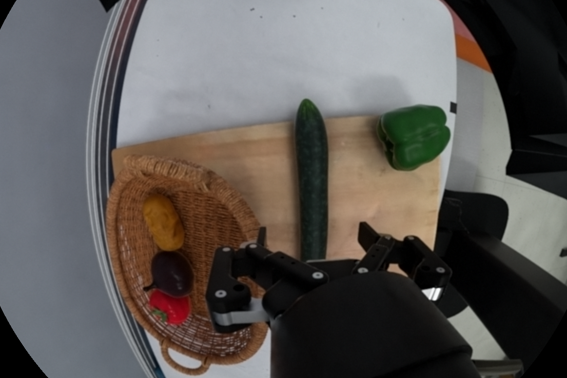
whats the distance to the point at (422, 190) from the gripper fingers
Answer in centimeters. Answer in JSON.
Answer: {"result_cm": 18.6}
Relative distance to fingertips: is the point at (164, 339) or the dark purple eggplant @ (169, 272) closer? Answer in JSON.
Answer: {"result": "dark purple eggplant @ (169, 272)"}
Tell me whether the jaws would still fall short of the yellow vegetable once pushed 10 cm along their axis. Answer in JSON.
Answer: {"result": false}
